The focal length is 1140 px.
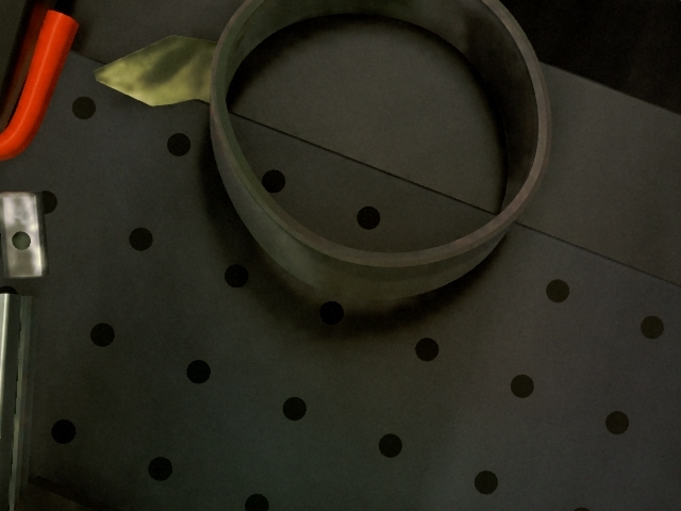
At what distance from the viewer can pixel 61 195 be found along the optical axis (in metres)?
0.284

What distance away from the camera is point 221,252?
0.933 ft

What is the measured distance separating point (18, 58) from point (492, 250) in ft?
0.407

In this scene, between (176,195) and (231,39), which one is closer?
(231,39)

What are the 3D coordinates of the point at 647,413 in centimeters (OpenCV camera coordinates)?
(7.6, 3.9, 28.5)

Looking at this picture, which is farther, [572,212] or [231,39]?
[572,212]

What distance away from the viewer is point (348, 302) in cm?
28.5

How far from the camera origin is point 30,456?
0.918ft

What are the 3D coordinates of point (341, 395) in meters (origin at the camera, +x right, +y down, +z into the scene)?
(0.000, 0.035, 0.283)

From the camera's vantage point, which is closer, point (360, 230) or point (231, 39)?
point (231, 39)

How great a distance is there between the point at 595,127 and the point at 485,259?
0.161ft

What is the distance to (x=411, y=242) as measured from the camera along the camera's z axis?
11.26 inches

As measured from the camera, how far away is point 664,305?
11.30 inches

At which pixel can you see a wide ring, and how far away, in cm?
[529, 138], 27.5 cm

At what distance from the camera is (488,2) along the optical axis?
27.8cm

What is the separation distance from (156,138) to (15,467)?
8.6cm

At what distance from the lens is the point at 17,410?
272 mm

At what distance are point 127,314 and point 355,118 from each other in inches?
3.07
